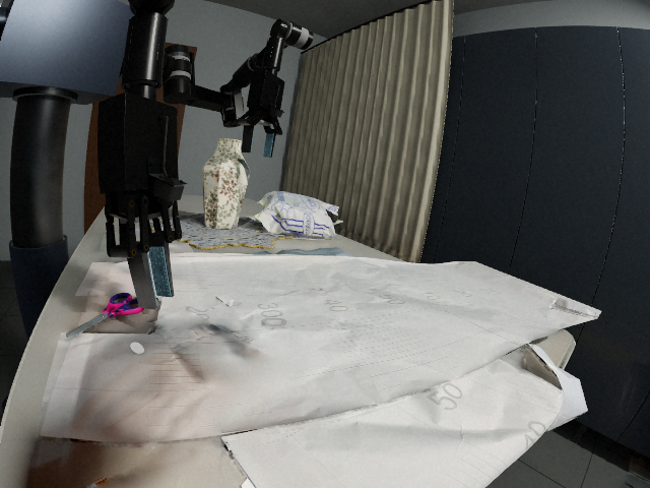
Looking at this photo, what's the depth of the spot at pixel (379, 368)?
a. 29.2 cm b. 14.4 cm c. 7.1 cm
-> a.
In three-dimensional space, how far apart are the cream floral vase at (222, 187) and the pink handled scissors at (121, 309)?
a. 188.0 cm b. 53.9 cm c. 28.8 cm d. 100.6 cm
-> b.
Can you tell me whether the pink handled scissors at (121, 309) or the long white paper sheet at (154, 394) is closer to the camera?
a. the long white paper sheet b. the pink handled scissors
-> a.
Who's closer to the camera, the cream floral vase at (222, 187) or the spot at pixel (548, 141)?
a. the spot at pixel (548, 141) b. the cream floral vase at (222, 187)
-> b.
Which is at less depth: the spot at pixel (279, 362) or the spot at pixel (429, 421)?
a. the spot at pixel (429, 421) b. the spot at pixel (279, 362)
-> a.
